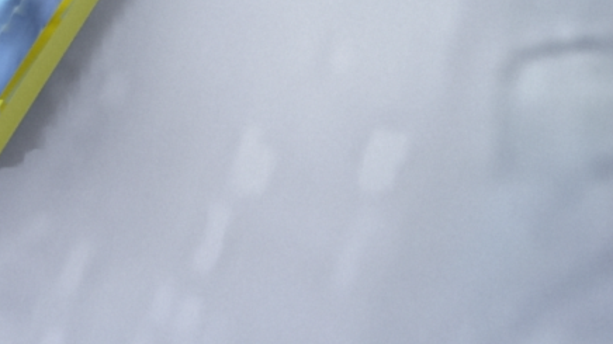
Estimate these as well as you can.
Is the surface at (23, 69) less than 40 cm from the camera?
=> Yep
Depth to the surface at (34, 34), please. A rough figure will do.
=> 19 cm
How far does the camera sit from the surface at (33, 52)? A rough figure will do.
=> 19 cm
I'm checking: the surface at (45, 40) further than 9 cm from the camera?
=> Yep
